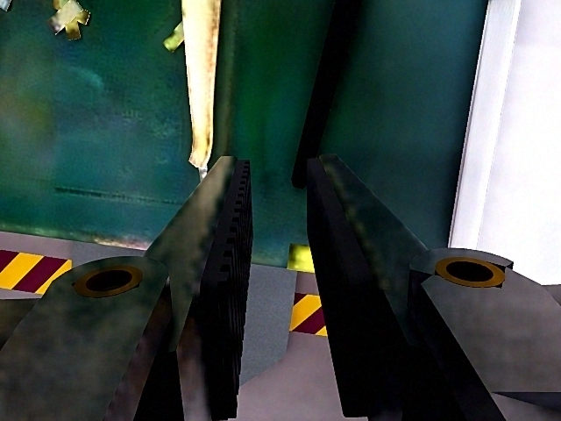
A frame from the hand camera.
<question>Determine whether the black tweezers located at (342, 27) is positioned at a distance of less than 40 centimeters from the camera.
A) Yes
B) No</question>
<answer>A)</answer>
<question>From the spot at pixel (311, 275), how far is the black tweezers located at (342, 27)?
A) 55.3 centimeters
B) 85.7 centimeters</question>
<answer>B)</answer>
<question>More than 8.1 centimeters between the camera and the spot at pixel (347, 280)?
A) Yes
B) No</question>
<answer>B)</answer>
<question>camera to the spot at pixel (311, 275) distance pls
A) 33.8 centimeters
B) 100.5 centimeters
C) 58.3 centimeters</question>
<answer>B)</answer>
<question>How much distance separates the camera from the spot at pixel (265, 346)?
A) 186.6 centimeters
B) 101.3 centimeters</question>
<answer>B)</answer>
